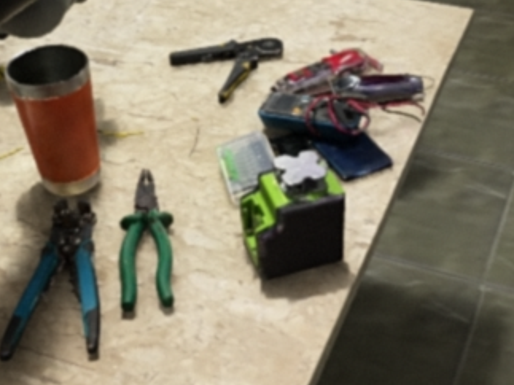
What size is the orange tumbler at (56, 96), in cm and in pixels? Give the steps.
True span: about 17.1 cm
Edges: (39, 46), (87, 189)
Span in the image = sqrt((87 - 39)^2 + (189 - 46)^2) = 151 px
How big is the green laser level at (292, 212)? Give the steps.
True span: about 12.4 cm
Edges: (278, 156), (307, 270)
Span in the image = sqrt((307 - 278)^2 + (270 - 156)^2) = 118 px
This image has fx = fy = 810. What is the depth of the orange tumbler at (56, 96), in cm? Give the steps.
Distance = focal length * true span / span in the image = 810 * 17.1 / 151 = 91.7 cm
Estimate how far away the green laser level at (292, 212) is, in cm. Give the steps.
Distance = focal length * true span / span in the image = 810 * 12.4 / 118 = 85.1 cm
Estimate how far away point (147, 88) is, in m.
1.126
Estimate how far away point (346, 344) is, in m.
1.670
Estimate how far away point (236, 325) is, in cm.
78.7
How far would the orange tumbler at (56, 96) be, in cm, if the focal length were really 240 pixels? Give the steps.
Distance = focal length * true span / span in the image = 240 * 17.1 / 151 = 27.2 cm
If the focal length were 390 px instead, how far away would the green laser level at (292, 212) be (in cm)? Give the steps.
Distance = focal length * true span / span in the image = 390 * 12.4 / 118 = 41.0 cm
